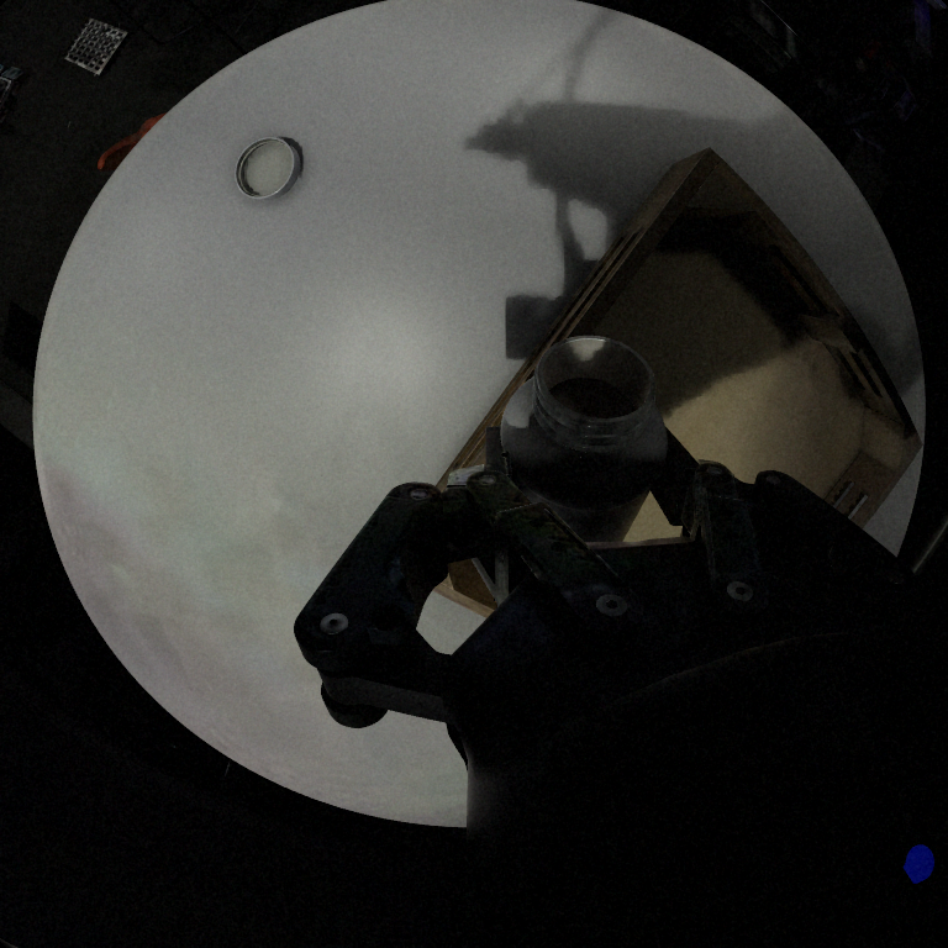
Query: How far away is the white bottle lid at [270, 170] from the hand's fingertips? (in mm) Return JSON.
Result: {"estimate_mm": 239}
